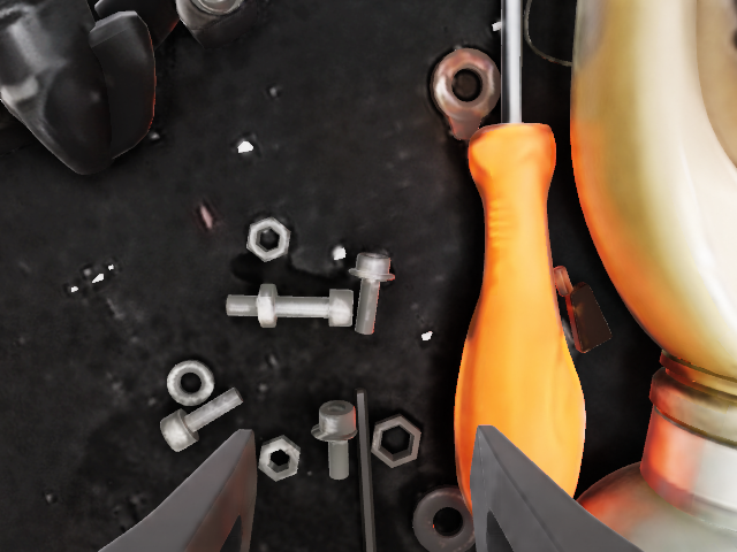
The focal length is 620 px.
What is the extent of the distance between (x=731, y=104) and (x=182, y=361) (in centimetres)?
13.9

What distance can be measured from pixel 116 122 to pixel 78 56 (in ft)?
0.055

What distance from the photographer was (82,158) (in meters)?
0.143

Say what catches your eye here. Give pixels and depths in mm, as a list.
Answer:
- long silver bolt (303,306): 160 mm
- small washer (203,392): 166 mm
- allen key (365,446): 167 mm
- small silver bolt (375,271): 158 mm
- copper washer (465,119): 163 mm
- orange screwdriver (507,160): 151 mm

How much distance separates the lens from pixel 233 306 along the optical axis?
16.0 centimetres

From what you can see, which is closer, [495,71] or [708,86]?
[708,86]

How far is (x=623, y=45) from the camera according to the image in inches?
4.81

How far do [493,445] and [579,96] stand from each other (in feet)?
0.278

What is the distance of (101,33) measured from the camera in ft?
0.446

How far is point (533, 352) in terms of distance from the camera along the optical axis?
149 mm

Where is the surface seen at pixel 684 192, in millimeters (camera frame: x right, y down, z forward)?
(61, -16, 118)

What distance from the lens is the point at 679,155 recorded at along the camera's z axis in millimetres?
117

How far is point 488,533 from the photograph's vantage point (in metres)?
0.100

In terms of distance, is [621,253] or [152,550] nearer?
[152,550]

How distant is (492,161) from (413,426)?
0.074 meters

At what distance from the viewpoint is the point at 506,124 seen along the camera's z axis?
0.500 ft

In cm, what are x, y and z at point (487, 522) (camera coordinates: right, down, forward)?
(2.0, 4.0, 10.1)

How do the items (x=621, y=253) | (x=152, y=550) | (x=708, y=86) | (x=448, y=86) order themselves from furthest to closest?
(x=448, y=86)
(x=621, y=253)
(x=708, y=86)
(x=152, y=550)
